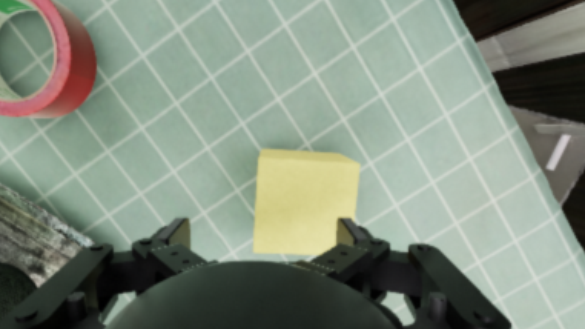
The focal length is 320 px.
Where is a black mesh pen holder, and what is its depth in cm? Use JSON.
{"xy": [20, 289], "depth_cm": 30.9}
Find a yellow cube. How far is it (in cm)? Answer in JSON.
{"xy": [284, 217], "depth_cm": 23.0}
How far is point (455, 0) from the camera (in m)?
0.55
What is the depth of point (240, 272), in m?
0.06
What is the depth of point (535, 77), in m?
0.53
